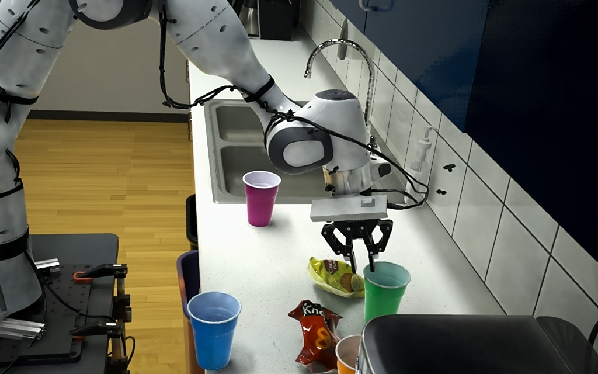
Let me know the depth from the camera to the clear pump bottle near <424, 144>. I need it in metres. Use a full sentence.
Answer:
The camera sees the clear pump bottle near <424, 144> at a depth of 1.75 m.
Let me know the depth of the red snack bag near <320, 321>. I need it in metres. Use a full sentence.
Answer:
The camera sees the red snack bag near <320, 321> at a depth of 1.22 m.
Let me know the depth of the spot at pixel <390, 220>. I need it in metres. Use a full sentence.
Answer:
The camera sees the spot at pixel <390, 220> at a depth of 1.25 m.
